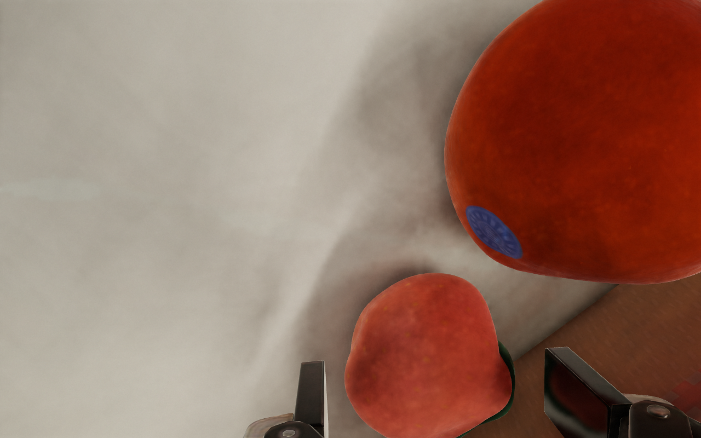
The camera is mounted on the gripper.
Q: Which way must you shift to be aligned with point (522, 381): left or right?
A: right
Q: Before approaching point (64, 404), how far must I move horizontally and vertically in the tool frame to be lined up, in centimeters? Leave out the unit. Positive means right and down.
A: -11.7, 1.1
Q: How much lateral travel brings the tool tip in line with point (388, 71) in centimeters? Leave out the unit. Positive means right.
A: -1.4
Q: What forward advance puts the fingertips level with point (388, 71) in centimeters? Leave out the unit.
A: 0.6
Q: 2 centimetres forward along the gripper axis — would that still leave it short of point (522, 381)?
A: yes
